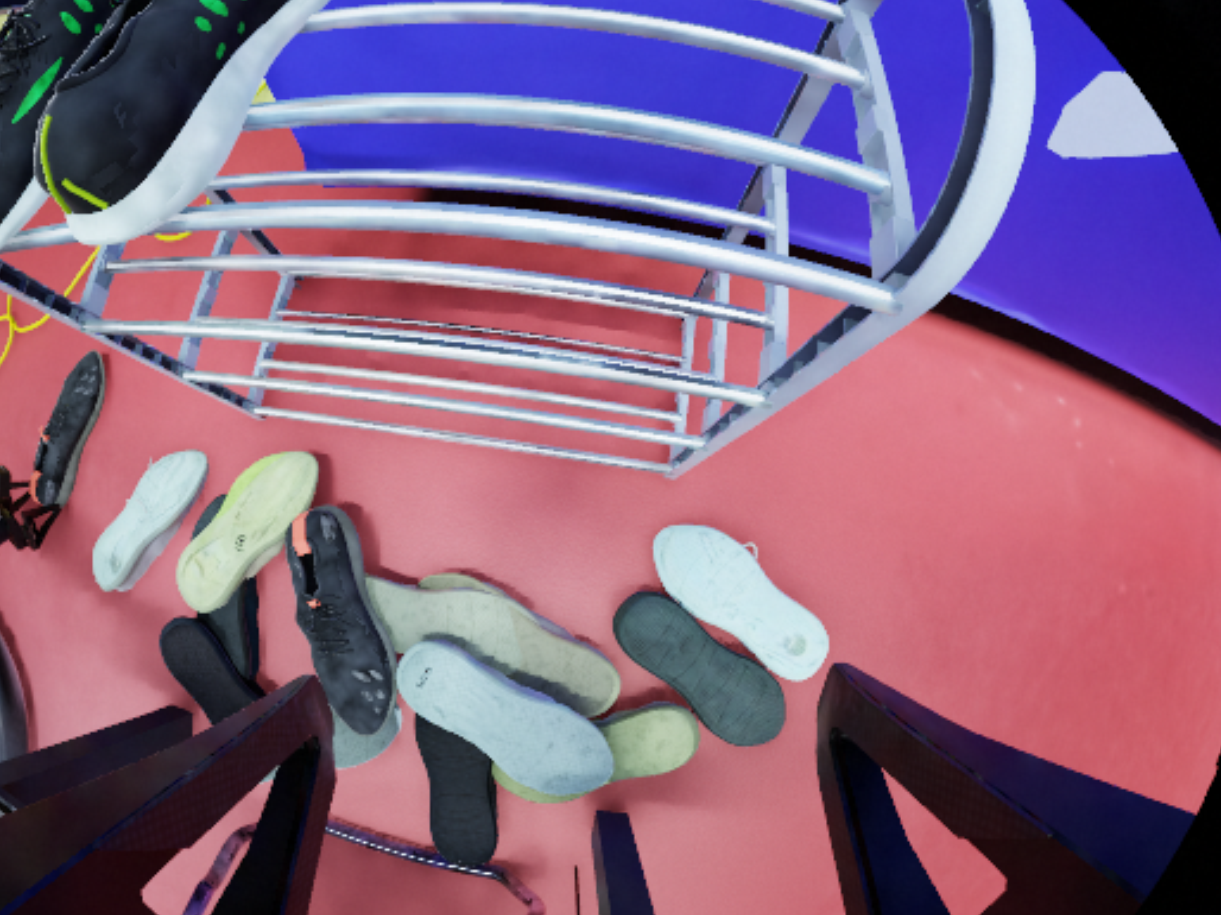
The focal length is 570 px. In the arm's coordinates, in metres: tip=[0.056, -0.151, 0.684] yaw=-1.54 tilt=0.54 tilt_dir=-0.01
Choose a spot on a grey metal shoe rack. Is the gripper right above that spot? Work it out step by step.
Grey metal shoe rack: pixel (975, 186)
Where the gripper would land: (560, 578)
Error right in the image ≈ 0.139 m
Error up in the image ≈ 0.140 m
Image right, in the arm's axes = (cos(yaw), sin(yaw)) = (cos(-1.54), sin(-1.54)) = (0.031, -1.000)
Image up, in the arm's axes = (-sin(yaw), cos(yaw)) = (1.000, 0.031)
Move = error right * image right + error up * image up = 0.139 * (0.031, -1.000) + 0.140 * (1.000, 0.031) = (0.144, -0.135) m
Target = tip + move = (0.056, -0.151) + (0.144, -0.135) = (0.200, -0.286) m
Distance to move = sqrt(0.144^2 + (-0.135)^2) = 0.197 m
Lined up (within 0.02 m)? 0.197 >= 0.02, so no
